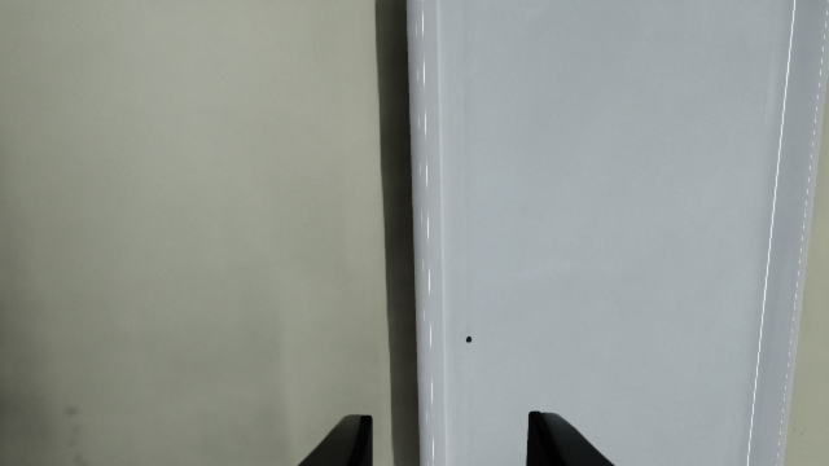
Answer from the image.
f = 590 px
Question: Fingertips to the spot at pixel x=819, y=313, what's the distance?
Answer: 10.5 in

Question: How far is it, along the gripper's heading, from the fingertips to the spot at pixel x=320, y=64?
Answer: 1.3 in

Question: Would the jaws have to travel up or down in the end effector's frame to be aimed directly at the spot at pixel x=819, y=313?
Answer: down

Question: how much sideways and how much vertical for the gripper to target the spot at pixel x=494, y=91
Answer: 0.5 in right, 2.8 in up

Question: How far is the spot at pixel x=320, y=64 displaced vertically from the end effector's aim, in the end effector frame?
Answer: 3.1 in up

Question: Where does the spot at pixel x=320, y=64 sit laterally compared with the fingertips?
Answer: 1.2 in left

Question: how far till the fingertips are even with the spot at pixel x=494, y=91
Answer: 2.3 in

